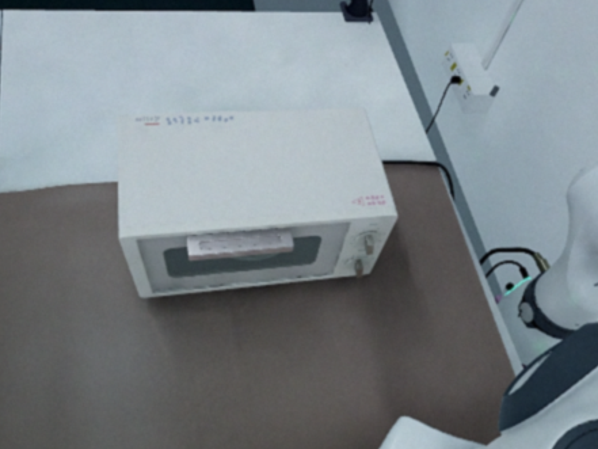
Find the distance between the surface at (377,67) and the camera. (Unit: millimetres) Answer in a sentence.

The distance between the camera and the surface at (377,67) comes out to 1169 millimeters.

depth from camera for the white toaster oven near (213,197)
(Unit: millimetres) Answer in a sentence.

In camera coordinates, the white toaster oven near (213,197) has a depth of 686 millimeters.

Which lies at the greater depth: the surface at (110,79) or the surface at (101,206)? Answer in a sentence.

Given the surface at (110,79) and the surface at (101,206), the farther one from the lens is the surface at (110,79).

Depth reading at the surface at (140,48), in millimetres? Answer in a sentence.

From the look of it, the surface at (140,48) is 1112 millimeters from the camera.

